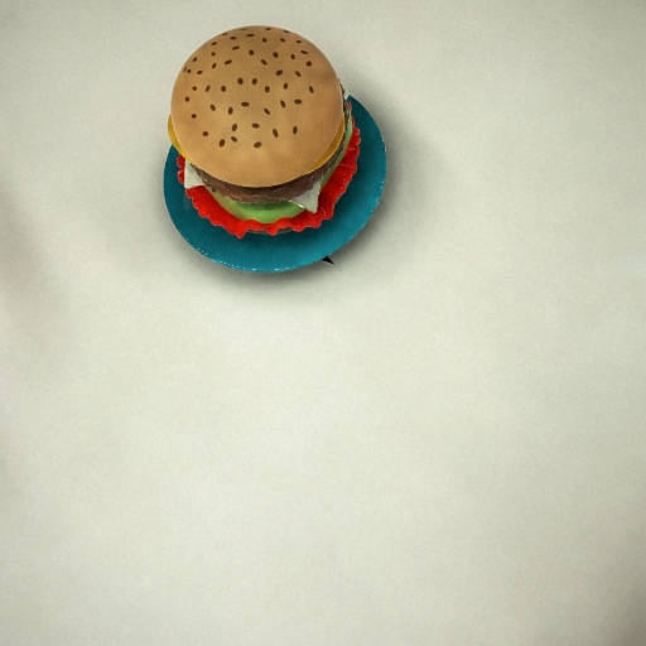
Estimate the camera's range to the point at (252, 345). (Unit: metres) Answer in JSON.
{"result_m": 0.302}

How far off is the point at (178, 145) from whoever took this picture, in metres? Answer in JSON.
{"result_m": 0.281}

What's the length of the vector from the toy burger seen at (276, 124) to the point at (311, 408), in metres? Answer in JSON.
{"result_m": 0.110}

Give the depth of the toy burger seen at (276, 124) relative to the camera. (Unit: metres) Answer in JSON.
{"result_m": 0.259}

